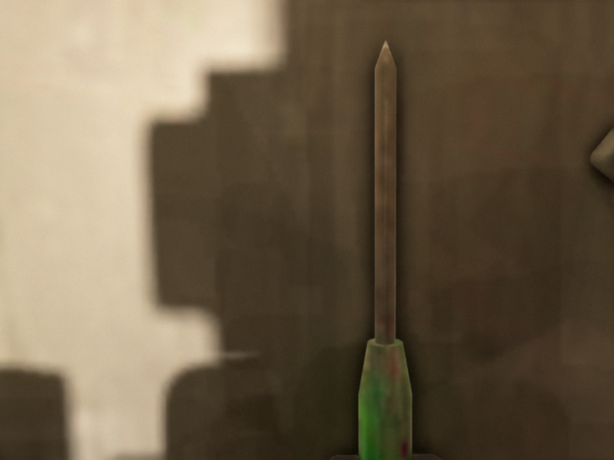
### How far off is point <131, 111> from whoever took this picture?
10.5 cm.

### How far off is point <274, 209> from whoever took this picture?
10.6 cm.

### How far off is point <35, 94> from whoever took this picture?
10.5 cm.

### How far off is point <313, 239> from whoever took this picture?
10.6 cm.

